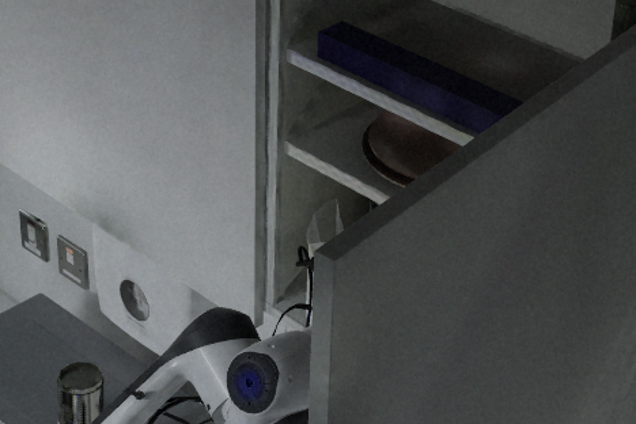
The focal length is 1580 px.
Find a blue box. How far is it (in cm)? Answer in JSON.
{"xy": [449, 84], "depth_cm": 180.3}
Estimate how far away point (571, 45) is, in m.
1.927
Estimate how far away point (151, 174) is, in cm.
221.1
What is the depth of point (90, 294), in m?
3.018
